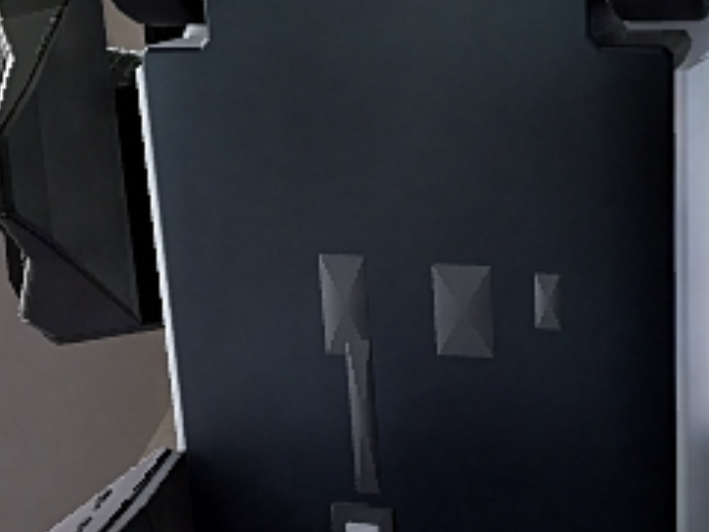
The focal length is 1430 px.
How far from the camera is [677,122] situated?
11.8 centimetres

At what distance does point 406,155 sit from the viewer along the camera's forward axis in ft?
0.417

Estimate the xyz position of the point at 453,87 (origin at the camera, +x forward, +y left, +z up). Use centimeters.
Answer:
(12.4, -0.9, 1.5)

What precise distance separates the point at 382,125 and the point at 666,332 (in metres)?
0.031

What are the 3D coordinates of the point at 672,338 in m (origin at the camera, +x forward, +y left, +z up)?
(0.123, -0.028, -0.006)

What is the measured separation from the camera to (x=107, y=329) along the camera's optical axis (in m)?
0.288

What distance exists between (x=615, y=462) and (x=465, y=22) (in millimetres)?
41

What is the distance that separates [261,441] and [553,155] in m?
0.042

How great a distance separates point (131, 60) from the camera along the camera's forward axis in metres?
0.392

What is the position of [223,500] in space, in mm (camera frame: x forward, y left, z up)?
(144, 13, -23)

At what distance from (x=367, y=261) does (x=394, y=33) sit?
21 mm

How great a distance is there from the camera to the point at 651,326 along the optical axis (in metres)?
0.123

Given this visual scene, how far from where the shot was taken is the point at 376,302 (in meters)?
0.132

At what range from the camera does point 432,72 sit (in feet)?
0.407

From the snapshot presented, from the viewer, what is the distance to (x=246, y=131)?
0.132m

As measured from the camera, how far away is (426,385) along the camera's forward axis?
13.2 centimetres
